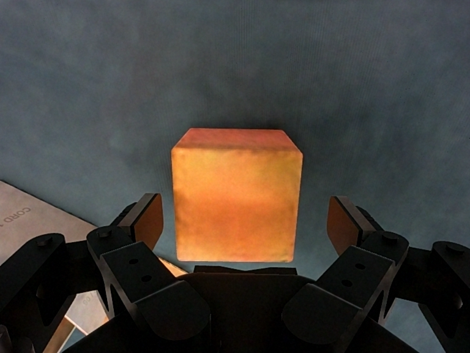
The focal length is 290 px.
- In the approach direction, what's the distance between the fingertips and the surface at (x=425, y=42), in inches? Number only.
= 2.9
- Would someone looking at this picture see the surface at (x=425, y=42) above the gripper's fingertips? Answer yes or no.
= Yes.
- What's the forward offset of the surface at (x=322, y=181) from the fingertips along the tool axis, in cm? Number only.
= 7.2
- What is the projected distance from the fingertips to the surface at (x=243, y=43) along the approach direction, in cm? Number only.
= 7.1
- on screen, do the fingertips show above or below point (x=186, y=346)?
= Above.
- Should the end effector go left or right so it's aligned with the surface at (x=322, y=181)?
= right
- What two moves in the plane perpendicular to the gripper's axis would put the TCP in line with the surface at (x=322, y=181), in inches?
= right: 2.4; down: 0.4
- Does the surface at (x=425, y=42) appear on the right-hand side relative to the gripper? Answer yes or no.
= Yes.
